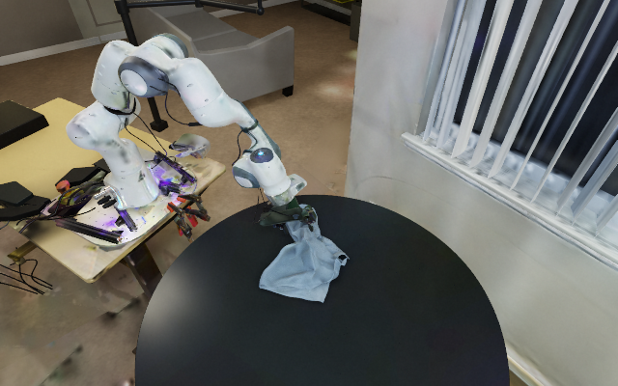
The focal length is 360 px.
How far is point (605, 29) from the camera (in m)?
1.023
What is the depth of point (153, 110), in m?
1.709
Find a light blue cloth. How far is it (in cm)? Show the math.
Position in the image: (298, 272)
Edge pixels: (282, 249), (337, 275)
Span in the image = sqrt((337 - 282)^2 + (275 - 249)^2) = 61 px
Actual span ≈ 20.7 cm
Depth = focal length * actual span / span in the image = 360 * 20.7 / 61 = 122.2 cm
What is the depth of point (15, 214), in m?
1.326
